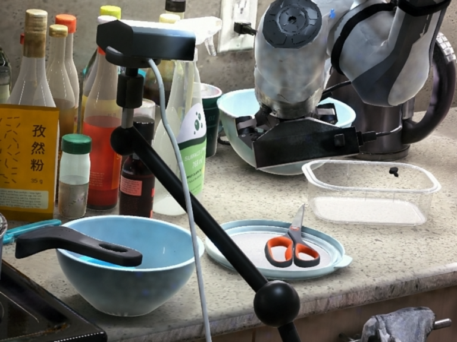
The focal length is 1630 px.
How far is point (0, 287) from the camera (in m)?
1.91
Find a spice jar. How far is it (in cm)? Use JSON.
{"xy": [68, 203], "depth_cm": 226.5}
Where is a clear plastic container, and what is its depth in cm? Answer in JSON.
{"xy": [362, 195], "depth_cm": 233.8}
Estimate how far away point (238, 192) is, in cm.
245.0
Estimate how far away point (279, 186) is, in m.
2.50
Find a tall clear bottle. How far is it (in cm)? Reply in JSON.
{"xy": [27, 86], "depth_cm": 221.4}
